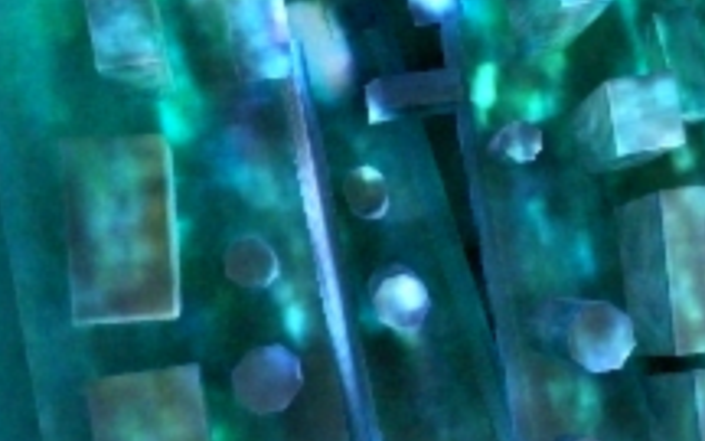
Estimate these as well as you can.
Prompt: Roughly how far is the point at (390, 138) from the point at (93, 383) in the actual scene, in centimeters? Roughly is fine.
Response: Around 6 centimeters

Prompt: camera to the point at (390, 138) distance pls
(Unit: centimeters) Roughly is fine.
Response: Around 14 centimeters

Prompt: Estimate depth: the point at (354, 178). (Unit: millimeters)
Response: Around 129 millimeters

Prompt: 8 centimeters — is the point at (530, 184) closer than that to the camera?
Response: Nope

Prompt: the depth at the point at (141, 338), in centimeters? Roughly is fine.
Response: Around 12 centimeters

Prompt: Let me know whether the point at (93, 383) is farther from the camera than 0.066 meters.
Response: Yep

